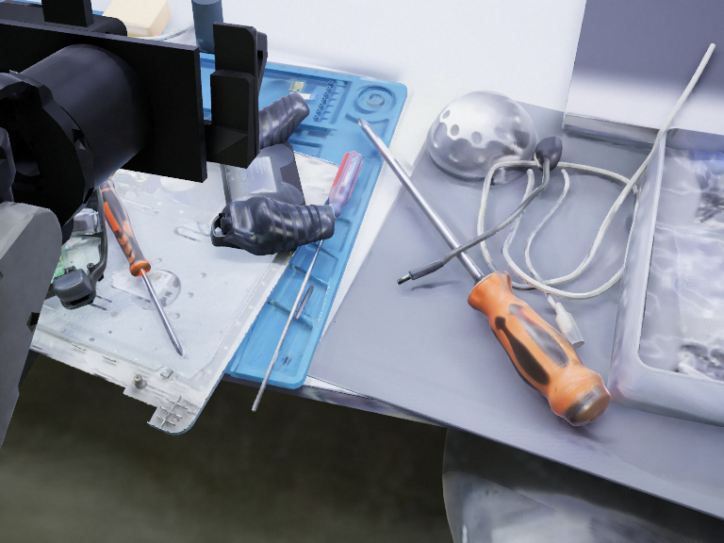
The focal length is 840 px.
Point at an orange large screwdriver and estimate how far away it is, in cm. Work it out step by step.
Location: (489, 293)
Edges: (475, 282), (598, 418)
Size in pixels = sqrt((598 - 475)**2 + (418 - 282)**2) = 183 px
True size ~ 11.6 cm
Depth = focal length * true size / size in pixels = 840 * 11.6 / 183 = 53.2 cm
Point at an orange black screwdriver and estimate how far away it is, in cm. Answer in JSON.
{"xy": [135, 260], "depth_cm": 58.3}
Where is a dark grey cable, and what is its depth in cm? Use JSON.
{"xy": [551, 155], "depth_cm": 63.0}
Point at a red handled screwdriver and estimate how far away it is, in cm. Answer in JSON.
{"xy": [342, 195], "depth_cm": 61.5}
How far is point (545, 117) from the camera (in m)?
0.685
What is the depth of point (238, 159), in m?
0.410
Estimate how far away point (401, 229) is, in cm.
61.7
